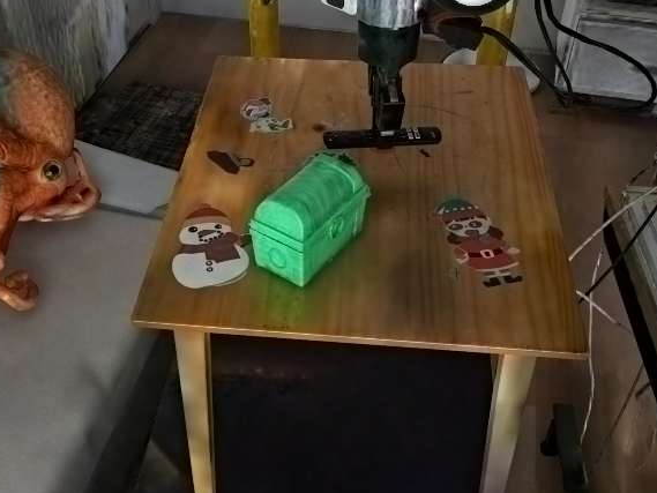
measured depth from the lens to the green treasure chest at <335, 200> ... 92 cm
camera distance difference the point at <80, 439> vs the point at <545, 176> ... 30 cm
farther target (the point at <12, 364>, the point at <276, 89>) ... the point at <12, 364>
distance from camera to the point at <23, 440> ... 137 cm
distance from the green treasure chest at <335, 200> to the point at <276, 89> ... 40 cm
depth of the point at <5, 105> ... 170 cm
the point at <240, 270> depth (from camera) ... 95 cm
